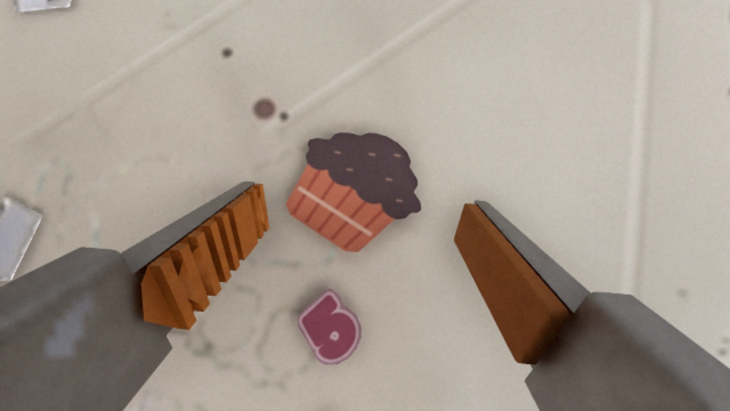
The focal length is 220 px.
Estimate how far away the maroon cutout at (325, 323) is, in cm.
8.1
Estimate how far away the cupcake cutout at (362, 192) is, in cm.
8.9
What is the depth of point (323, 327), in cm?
8.5
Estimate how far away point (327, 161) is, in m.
0.091
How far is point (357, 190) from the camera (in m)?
0.089
